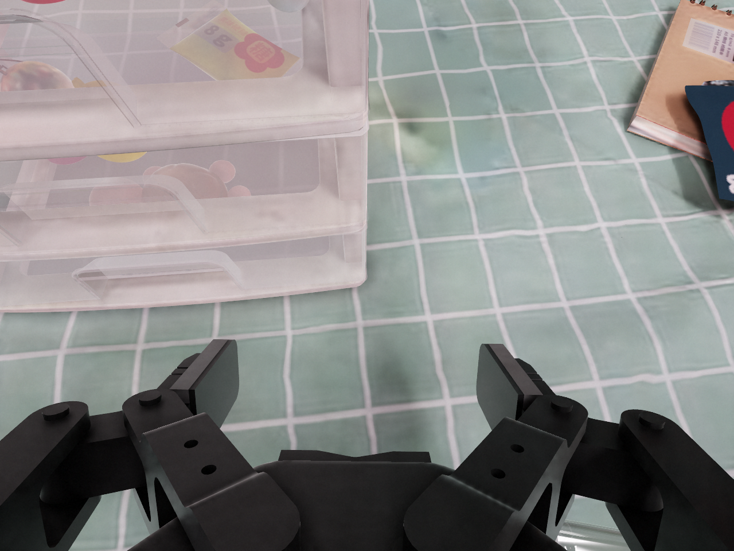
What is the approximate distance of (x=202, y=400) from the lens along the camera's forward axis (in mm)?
116

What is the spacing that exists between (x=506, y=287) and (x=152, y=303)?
20.0 cm

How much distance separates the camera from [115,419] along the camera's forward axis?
104 millimetres

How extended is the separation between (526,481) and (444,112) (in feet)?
0.92

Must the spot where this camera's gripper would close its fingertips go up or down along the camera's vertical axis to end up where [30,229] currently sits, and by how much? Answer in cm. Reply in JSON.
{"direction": "up", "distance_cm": 5.0}

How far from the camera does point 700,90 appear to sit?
0.29 m

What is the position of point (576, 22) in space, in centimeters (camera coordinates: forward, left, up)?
(34.7, -16.9, 20.5)

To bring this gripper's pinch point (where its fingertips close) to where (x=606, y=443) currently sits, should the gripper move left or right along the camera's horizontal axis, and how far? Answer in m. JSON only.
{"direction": "right", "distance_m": 0.058}

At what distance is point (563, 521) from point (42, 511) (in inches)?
4.63

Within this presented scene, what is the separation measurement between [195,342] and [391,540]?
192 millimetres

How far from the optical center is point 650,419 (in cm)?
9.7

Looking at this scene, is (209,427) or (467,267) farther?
(467,267)

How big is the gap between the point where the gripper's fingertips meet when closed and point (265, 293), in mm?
102

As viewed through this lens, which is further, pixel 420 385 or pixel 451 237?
pixel 451 237

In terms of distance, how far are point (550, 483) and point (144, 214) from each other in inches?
7.19

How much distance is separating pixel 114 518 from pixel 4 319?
0.417 ft

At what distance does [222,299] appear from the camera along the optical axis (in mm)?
240

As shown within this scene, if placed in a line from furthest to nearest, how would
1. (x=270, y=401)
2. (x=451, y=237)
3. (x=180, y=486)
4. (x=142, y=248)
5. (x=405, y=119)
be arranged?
(x=405, y=119) > (x=451, y=237) > (x=270, y=401) > (x=142, y=248) > (x=180, y=486)

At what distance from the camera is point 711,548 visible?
69 mm

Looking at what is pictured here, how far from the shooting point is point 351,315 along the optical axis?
0.789 feet

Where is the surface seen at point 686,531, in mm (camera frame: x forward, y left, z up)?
(76, -56, -45)

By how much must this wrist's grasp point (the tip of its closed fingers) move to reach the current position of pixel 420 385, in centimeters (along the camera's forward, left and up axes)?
(6.4, -3.0, -2.6)

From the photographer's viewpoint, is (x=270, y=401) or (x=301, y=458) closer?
(x=301, y=458)

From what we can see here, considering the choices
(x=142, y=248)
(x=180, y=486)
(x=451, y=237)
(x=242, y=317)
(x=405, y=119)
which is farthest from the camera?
(x=405, y=119)

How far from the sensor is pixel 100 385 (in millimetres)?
221

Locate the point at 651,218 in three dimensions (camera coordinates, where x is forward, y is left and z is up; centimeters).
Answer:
(27.1, -18.0, 3.6)

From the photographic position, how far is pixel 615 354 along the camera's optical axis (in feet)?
0.75
